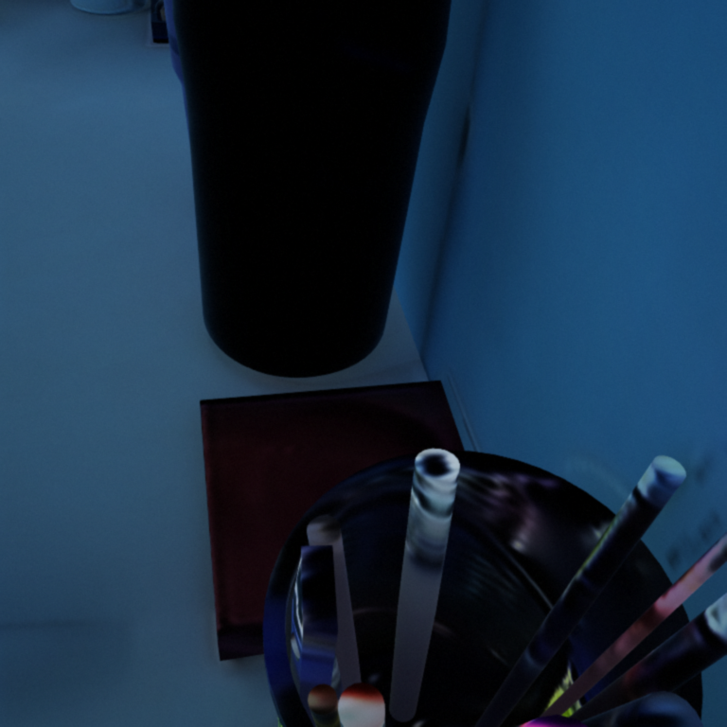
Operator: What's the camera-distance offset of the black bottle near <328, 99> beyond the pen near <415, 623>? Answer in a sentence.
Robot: The range offset of the black bottle near <328, 99> beyond the pen near <415, 623> is 4.1cm.
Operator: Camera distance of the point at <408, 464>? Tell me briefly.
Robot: Measured from the camera, the point at <408, 464> is 18.2cm away.
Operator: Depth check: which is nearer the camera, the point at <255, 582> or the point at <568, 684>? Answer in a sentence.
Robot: Of the point at <568, 684> and the point at <255, 582>, the one nearer the lens is the point at <568, 684>.
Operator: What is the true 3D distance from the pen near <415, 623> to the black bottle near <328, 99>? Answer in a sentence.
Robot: Between the pen near <415, 623> and the black bottle near <328, 99>, the distance is 16.1cm.
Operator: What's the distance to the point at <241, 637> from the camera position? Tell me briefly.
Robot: The depth of the point at <241, 637> is 23.5cm.
